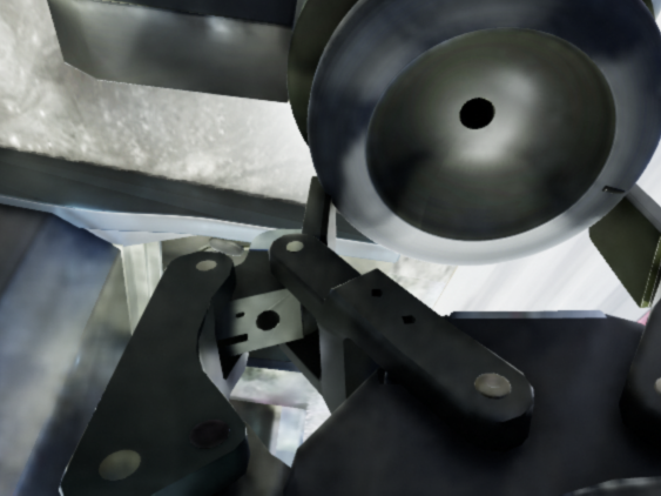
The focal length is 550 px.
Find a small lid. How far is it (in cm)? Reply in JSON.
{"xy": [473, 165], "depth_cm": 15.6}
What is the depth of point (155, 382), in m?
0.09
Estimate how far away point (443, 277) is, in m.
0.49
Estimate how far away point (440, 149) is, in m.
0.15
